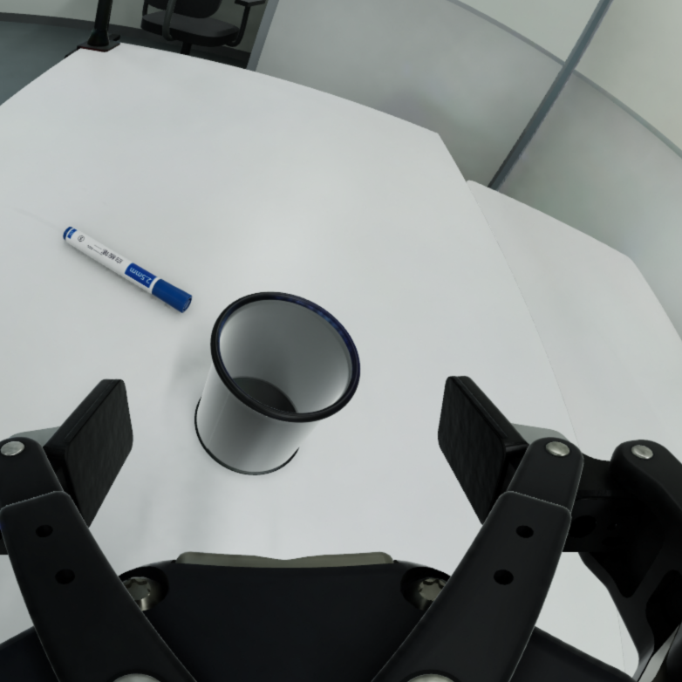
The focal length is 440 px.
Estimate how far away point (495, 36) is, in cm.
114.6
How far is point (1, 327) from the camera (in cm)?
30.4
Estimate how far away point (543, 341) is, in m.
0.514
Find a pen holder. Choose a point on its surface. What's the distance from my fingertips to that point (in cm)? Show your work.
Where the fingertips would meet: at (285, 391), depth: about 12.7 cm
Pen holder: at (290, 360), depth: about 32.1 cm
Ahead = object depth - fingertip depth = 32.1 - 12.7 = 19.4 cm
Right of the fingertips: about 0.4 cm
Down from the fingertips: about 2.2 cm
Total distance = sqrt(ahead^2 + right^2 + down^2) = sqrt(19.4^2 + 0.4^2 + 2.2^2) = 19.5 cm
